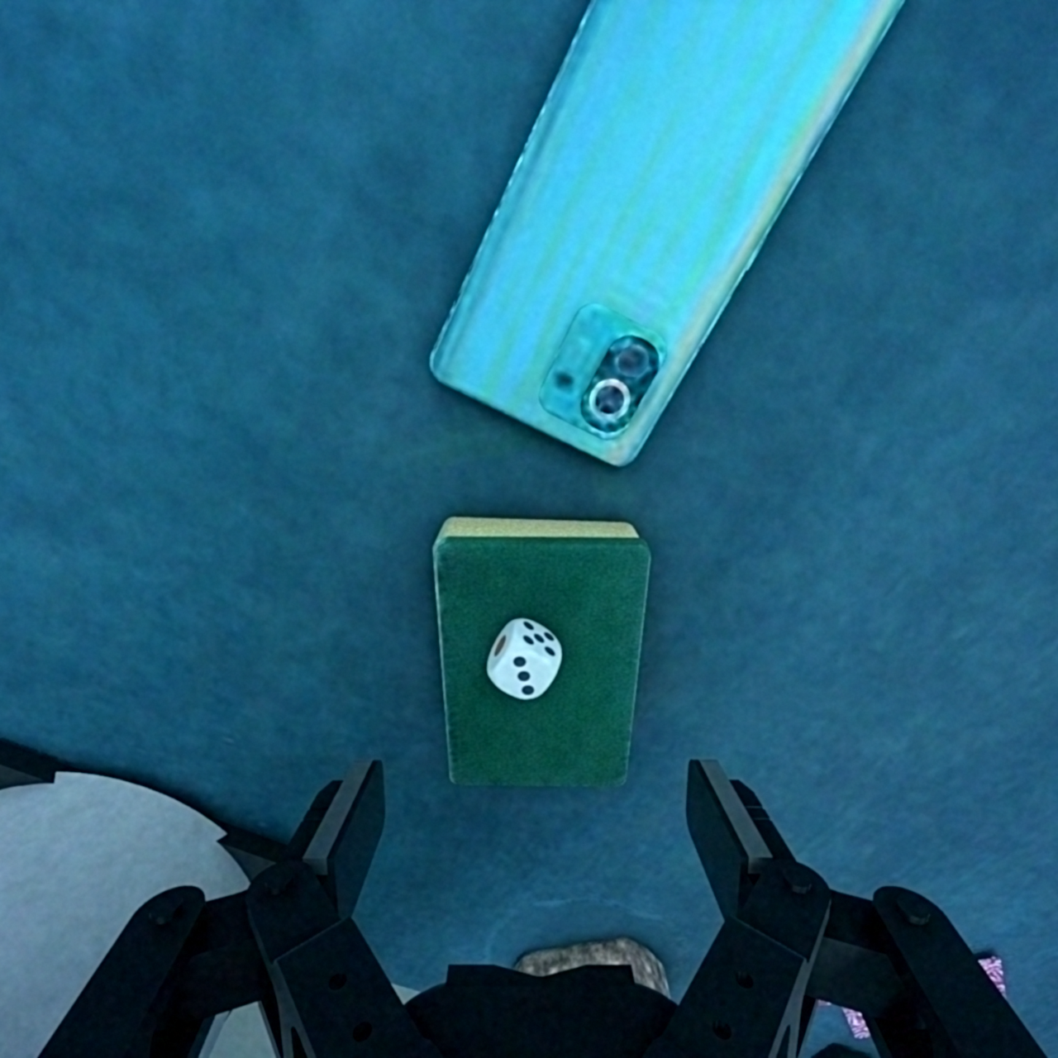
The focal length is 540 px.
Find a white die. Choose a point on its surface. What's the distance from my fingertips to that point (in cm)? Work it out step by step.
Where the fingertips would meet: pixel (535, 774), depth ≈ 15.7 cm
White die: pixel (527, 658), depth ≈ 15.9 cm
Forward = object depth - fingertip depth = 15.9 - 15.7 = 0.2 cm
Right of the fingertips ≈ -0.2 cm
Down from the fingertips ≈ -3.4 cm
Straight-line distance = √(forward² + right² + down²) = √(0.2² + (-0.2)² + (-3.4)²) = 3.4 cm
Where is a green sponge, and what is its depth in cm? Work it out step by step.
Position in the image: (591, 575)
Opposite edges: (440, 651), (639, 653)
Size in pixels = √((639 - 440)² + (653 - 651)²) = 199 px
Physical size ≈ 6.6 cm
Depth = focal length · physical size / size in pixels = 540 · 6.6 / 199 = 17.9 cm
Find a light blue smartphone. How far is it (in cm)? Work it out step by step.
Position in the image: (687, 165)
Opposite edges: (539, 114), (762, 243)
Size in pixels = √((762 - 539)² + (243 - 114)²) = 258 px
Physical size ≈ 6.8 cm
Depth = focal length · physical size / size in pixels = 540 · 6.8 / 258 = 14.2 cm
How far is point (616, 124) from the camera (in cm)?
13.7
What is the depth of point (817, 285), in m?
0.16
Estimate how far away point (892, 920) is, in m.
0.10
